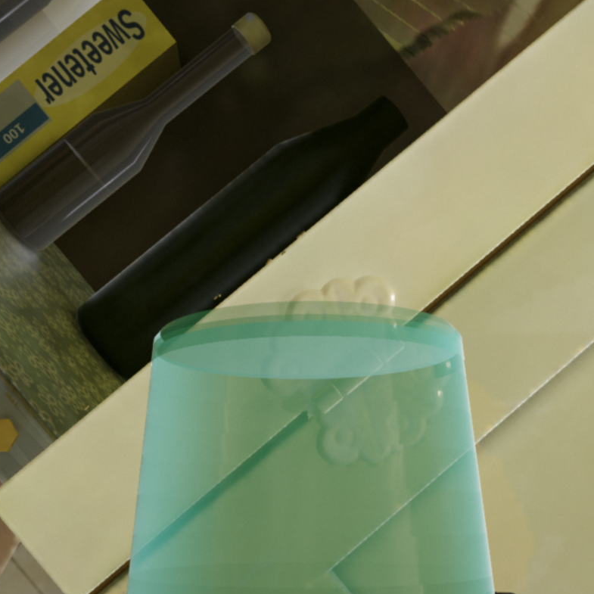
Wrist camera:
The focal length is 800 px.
Operator: Distance of the slender grey bottle located at (99, 147) from the lens (centimetres)? No need to be exact. Just the number.
Robot: 47
Operator: What depth does the camera see point (551, 246) at (centimetres)? No need to be exact. Just the number.
Robot: 26
Operator: What's the camera depth reading for point (63, 491) (centimetres)? No need to be exact. Just the number.
Robot: 25
Operator: Can you see whether point (550, 364) or point (145, 240) is farther from the camera?
Robot: point (145, 240)
Operator: distance from camera to point (26, 254) (centimetres)? No need to be exact. Just the number.
Robot: 45
Operator: What is the distance between the camera and point (45, 110) (centimetres)? No need to be exact. Just the number.
Robot: 48
